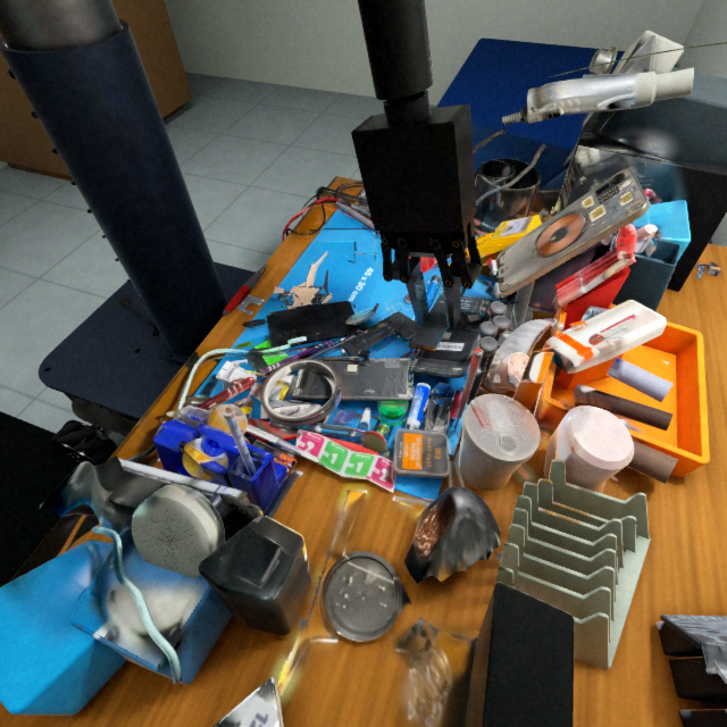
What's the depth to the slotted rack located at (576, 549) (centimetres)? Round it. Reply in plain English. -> The slotted rack located at (576, 549) sits 36 cm from the camera.
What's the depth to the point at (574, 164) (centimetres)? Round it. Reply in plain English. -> The point at (574, 164) sits 54 cm from the camera.
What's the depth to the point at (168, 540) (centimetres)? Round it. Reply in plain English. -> The point at (168, 540) sits 30 cm from the camera.
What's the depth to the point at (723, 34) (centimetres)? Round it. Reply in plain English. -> The point at (723, 34) sits 144 cm from the camera.
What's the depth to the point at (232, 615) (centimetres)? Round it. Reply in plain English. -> The point at (232, 615) sits 35 cm from the camera.
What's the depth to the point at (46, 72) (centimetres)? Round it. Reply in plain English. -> The point at (46, 72) sits 52 cm from the camera.
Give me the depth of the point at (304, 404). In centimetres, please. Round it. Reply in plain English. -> Relative to the camera, the point at (304, 404) sits at a depth of 47 cm.
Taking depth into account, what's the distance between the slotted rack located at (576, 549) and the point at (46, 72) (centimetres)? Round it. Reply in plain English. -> Between the slotted rack located at (576, 549) and the point at (46, 72), the distance is 77 cm.
